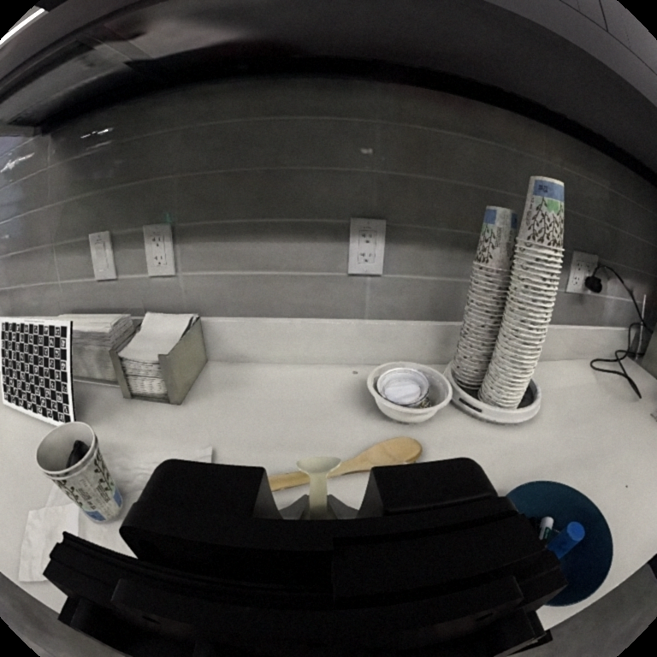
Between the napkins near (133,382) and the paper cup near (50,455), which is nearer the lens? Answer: the paper cup
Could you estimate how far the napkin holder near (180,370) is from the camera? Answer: about 0.518 m
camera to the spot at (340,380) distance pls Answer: about 0.617 m
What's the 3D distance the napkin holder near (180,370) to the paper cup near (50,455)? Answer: about 0.301 m
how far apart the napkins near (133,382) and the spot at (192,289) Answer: about 0.236 m
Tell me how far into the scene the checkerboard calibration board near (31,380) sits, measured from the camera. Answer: about 0.394 m
